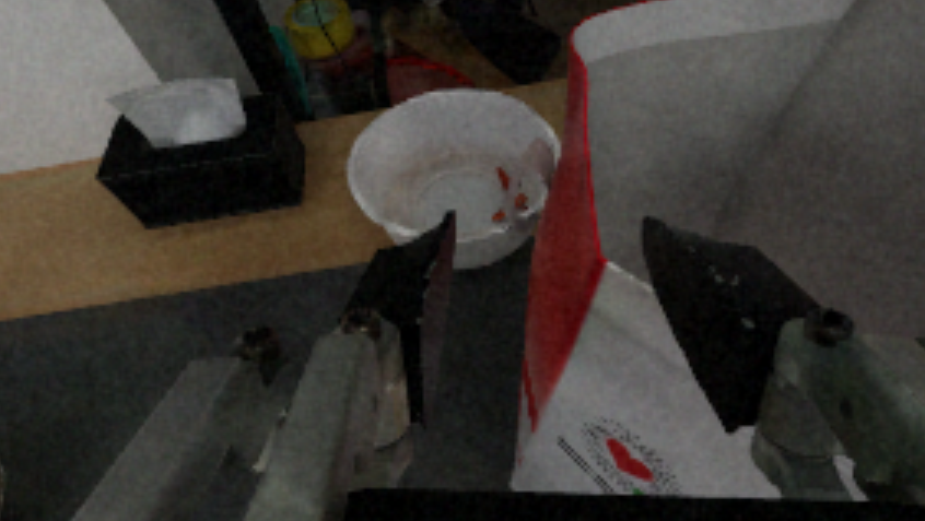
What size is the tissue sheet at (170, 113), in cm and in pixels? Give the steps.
Real span ~ 12.5 cm
Opposite edges: (128, 120), (239, 103)
Span in pixels = sqrt((239 - 128)**2 + (120 - 103)**2) = 112 px
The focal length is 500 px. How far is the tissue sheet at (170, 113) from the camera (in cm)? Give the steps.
Depth = focal length * real span / span in pixels = 500 * 12.5 / 112 = 55.8 cm
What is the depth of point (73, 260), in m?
0.624
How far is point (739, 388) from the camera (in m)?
0.074
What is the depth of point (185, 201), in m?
0.616
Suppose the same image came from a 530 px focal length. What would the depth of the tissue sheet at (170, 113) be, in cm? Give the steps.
Depth = focal length * real span / span in pixels = 530 * 12.5 / 112 = 59.2 cm
